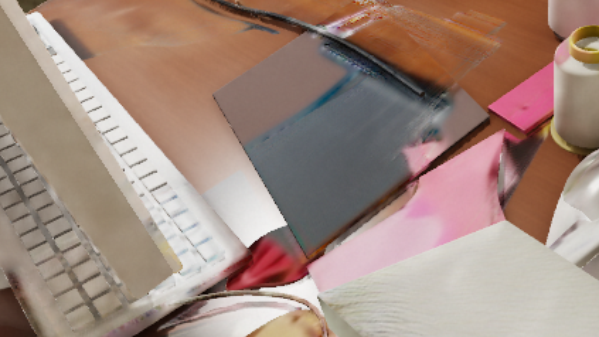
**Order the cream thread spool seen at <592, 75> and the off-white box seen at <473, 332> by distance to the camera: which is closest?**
off-white box

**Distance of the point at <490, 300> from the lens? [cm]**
38

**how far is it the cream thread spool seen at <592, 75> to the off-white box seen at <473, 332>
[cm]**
26

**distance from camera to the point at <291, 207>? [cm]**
63

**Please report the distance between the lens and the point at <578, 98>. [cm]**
57

